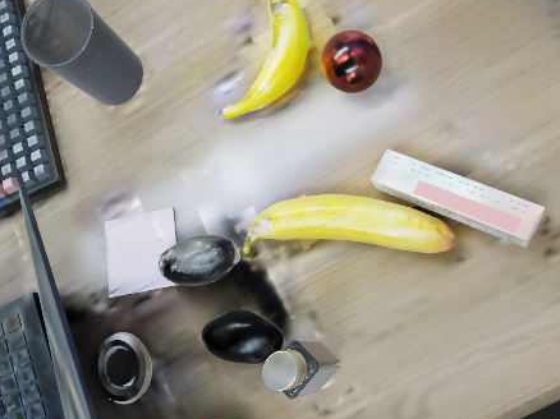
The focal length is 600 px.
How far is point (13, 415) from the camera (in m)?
0.57
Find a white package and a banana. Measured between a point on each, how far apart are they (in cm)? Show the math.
White package: at (403, 170), depth ≈ 51.3 cm
Banana: at (281, 67), depth ≈ 56.3 cm
Offset across the image ≈ 15.1 cm
Depth offset = 56.3 − 51.3 = 5.0 cm
Straight-line distance = √(offset across the image² + depth offset²) = √(15.1² + 5.0²) = 15.9 cm
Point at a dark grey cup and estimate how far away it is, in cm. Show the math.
Location: (64, 17)
Edges: (57, 75), (107, 24)
Size in the image = √((107 − 57)² + (75 − 24)²) = 71 px
True size ≈ 6.8 cm
Distance from the camera = focal length × true size / size in the image = 600 × 6.8 / 71 = 57.5 cm
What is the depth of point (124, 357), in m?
0.56
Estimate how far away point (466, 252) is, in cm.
51.6
